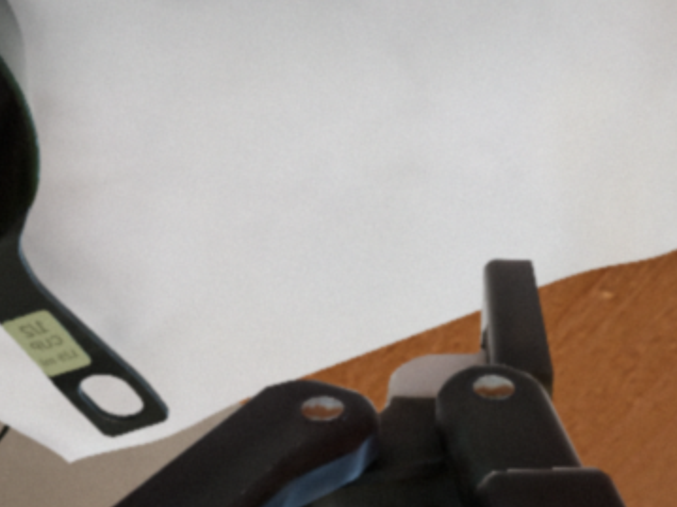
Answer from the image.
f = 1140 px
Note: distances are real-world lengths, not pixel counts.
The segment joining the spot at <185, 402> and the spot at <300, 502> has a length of two hundred sixty-four millimetres.
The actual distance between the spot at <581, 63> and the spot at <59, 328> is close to one hundred forty-seven millimetres.
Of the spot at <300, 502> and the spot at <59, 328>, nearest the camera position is the spot at <300, 502>.
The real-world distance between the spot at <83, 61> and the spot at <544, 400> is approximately one hundred ninety-nine millimetres.
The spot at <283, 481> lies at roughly one hundred seven millimetres from the camera.
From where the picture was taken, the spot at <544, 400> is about one hundred eighteen millimetres away.
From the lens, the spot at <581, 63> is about two hundred eighty-one millimetres away.
